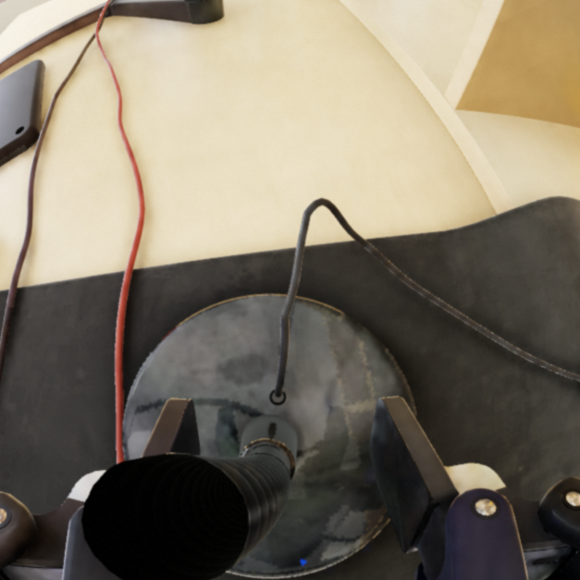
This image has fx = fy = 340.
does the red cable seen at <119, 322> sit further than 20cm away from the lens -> No.
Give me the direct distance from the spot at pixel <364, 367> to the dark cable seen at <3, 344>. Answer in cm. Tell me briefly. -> About 18.8cm.
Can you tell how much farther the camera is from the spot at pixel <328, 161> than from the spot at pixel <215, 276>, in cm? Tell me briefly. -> Approximately 3.7cm.
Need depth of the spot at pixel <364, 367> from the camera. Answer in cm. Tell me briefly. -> Roughly 12.8cm.
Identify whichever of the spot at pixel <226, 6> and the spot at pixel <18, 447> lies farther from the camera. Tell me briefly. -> That would be the spot at pixel <226, 6>.
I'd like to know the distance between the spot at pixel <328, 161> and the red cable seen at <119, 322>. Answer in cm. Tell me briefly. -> I'd say 15.3cm.
